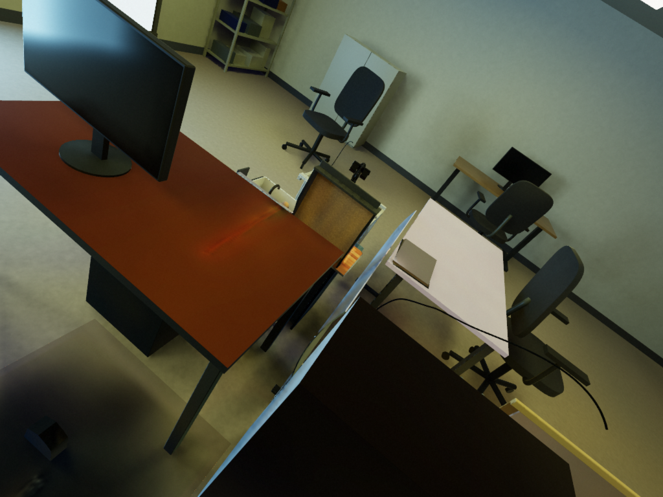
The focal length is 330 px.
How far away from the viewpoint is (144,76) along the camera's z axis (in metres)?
0.855

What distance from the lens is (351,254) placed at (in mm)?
1796

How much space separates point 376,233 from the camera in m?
3.338

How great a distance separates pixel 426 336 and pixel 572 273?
1093 mm

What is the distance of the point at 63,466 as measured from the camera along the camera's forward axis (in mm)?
1066

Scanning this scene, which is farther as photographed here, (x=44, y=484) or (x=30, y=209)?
(x=30, y=209)

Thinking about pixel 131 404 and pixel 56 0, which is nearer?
pixel 56 0

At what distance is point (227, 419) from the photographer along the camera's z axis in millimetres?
1410

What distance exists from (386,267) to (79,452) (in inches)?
92.07

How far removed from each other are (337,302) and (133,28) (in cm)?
182.0

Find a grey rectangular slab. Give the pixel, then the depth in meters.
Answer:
[412,265], 1.661 meters

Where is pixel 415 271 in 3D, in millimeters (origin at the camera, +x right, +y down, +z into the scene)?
(419, 114, 1634)

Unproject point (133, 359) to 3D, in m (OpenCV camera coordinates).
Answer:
(-0.839, 0.471, 1.398)

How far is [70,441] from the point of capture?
3.674 feet

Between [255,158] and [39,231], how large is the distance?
1.943 meters

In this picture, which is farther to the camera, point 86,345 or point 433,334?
point 433,334

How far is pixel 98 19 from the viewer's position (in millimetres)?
848

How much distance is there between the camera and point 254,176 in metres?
2.973
